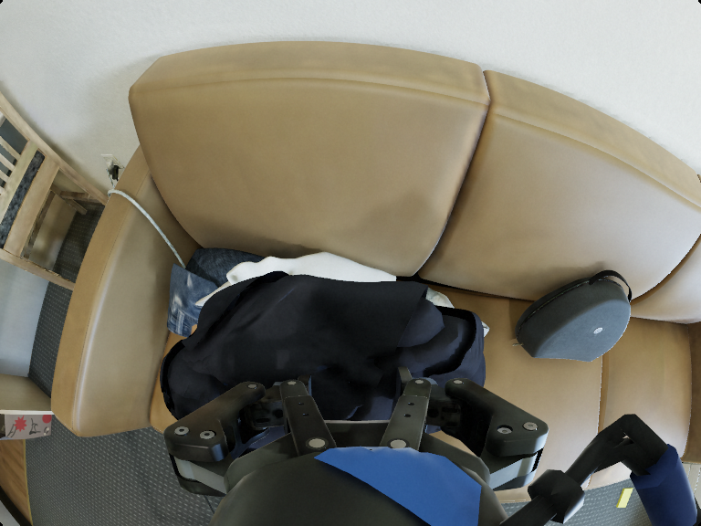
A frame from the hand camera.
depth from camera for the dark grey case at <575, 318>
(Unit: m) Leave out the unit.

0.447

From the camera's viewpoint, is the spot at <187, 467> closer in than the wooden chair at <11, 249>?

yes

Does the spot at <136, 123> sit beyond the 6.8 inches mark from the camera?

yes

